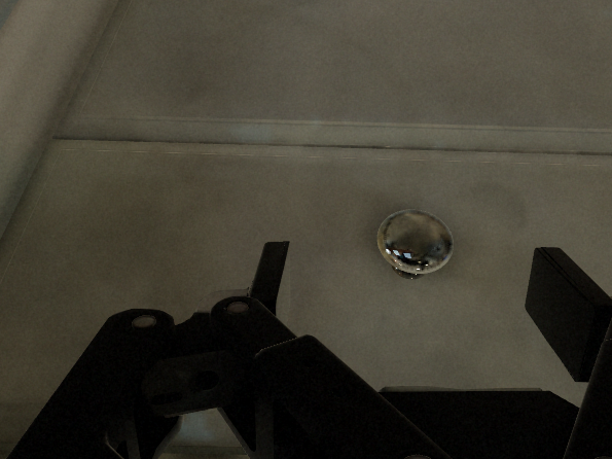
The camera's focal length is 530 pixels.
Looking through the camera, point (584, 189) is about 25.6 centimetres away.
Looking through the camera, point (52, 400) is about 8.8 centimetres away.
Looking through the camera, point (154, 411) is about 11.1 centimetres away.
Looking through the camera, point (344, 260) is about 23.2 centimetres away.
